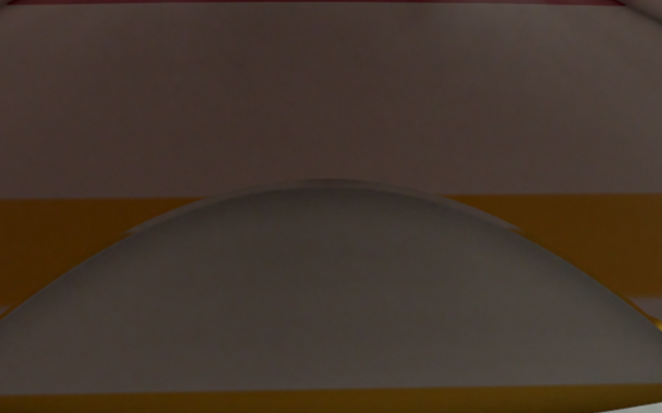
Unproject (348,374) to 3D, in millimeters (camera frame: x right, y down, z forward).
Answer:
(2, 15, 33)

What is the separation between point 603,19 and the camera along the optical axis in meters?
0.04

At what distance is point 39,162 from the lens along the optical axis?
19 mm

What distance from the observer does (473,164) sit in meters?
0.02

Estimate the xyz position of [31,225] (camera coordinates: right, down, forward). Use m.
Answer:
(-0.013, 0.001, 0.016)

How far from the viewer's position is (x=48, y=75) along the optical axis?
2.5cm

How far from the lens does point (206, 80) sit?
2.5 cm

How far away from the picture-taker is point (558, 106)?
0.075 feet

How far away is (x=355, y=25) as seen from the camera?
0.03 metres

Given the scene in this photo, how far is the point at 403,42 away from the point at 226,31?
0.054ft

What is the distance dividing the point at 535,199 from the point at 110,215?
0.02 metres

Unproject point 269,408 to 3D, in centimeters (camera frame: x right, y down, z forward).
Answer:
(-0.5, 1.7, 3.1)

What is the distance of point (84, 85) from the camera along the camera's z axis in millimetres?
24

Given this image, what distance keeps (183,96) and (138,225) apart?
11mm

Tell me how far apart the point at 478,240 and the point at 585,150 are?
0.97 inches

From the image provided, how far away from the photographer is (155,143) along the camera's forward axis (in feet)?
0.07

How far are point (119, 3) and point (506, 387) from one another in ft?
0.18
